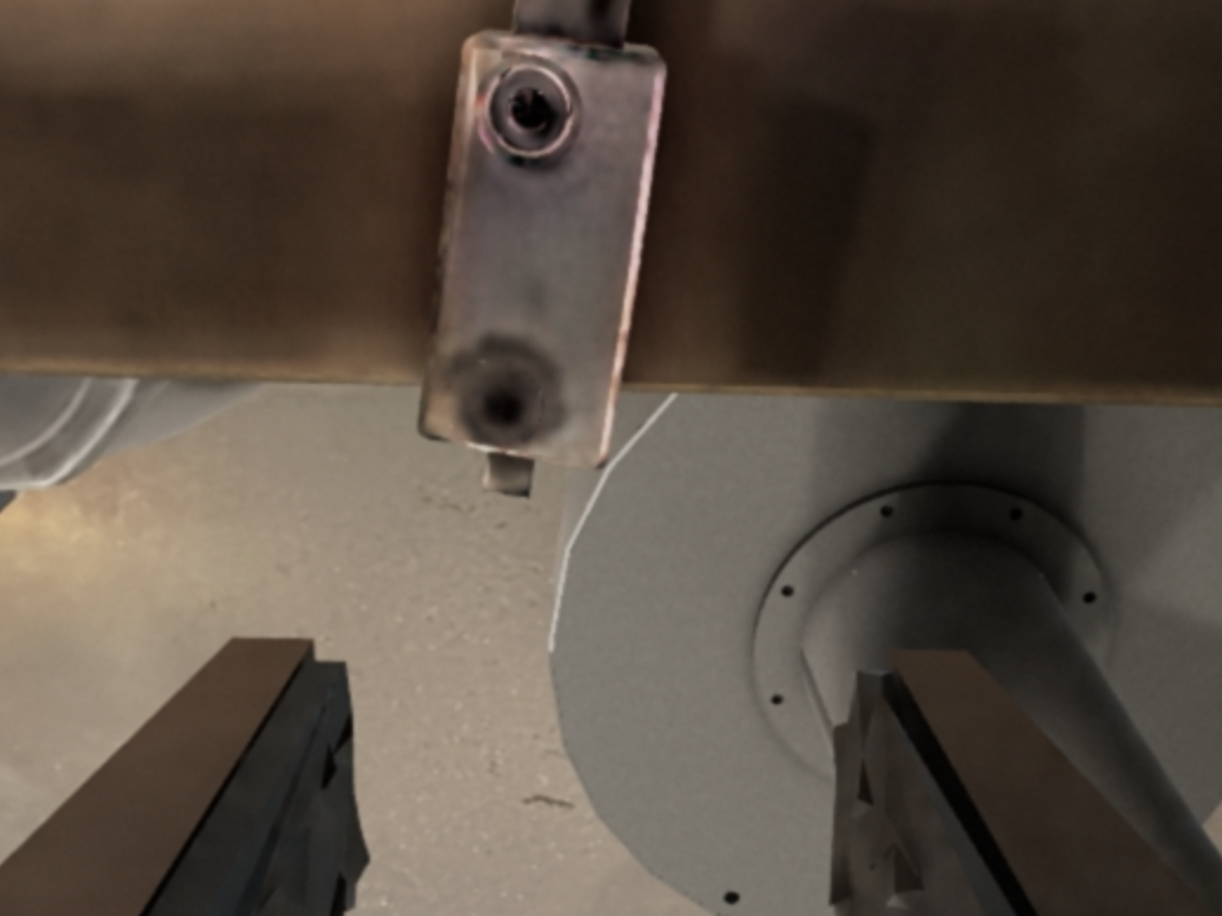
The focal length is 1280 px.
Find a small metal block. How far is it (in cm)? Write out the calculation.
Position in the image: (523, 271)
Opposite edges: (445, 193), (644, 221)
Apparent size = √((644 - 445)² + (221 - 193)²) = 201 px
Actual size ≈ 1.9 cm
Distance = focal length × actual size / apparent size = 1280 × 1.9 / 201 = 12.1 cm
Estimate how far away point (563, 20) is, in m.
0.115
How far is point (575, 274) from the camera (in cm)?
12.2
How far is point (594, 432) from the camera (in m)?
0.128
